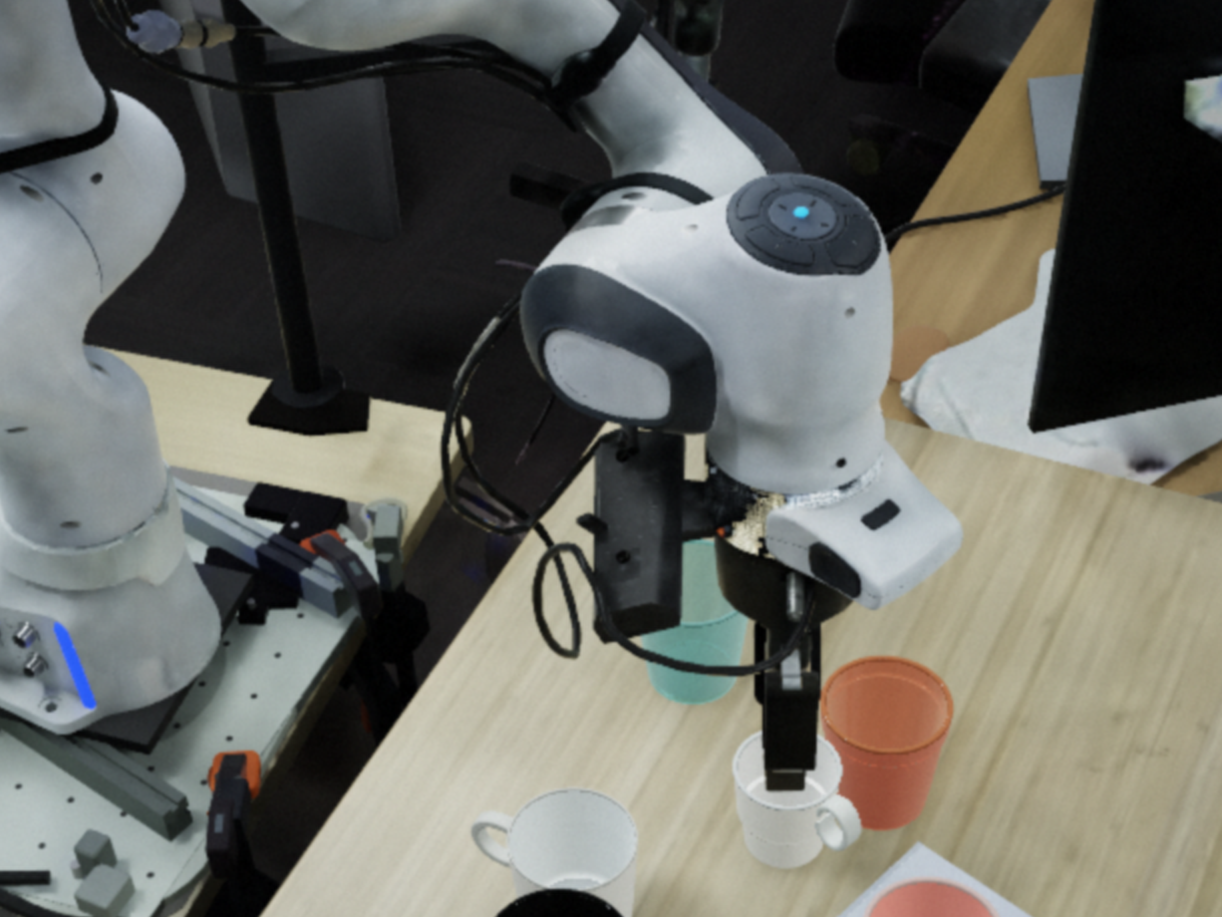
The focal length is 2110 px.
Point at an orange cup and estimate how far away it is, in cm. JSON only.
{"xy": [901, 745], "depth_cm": 128.1}
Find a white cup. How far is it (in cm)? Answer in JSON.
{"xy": [594, 835], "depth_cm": 122.6}
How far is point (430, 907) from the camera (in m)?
1.250
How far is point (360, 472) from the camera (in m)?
1.665
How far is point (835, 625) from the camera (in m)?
1.380
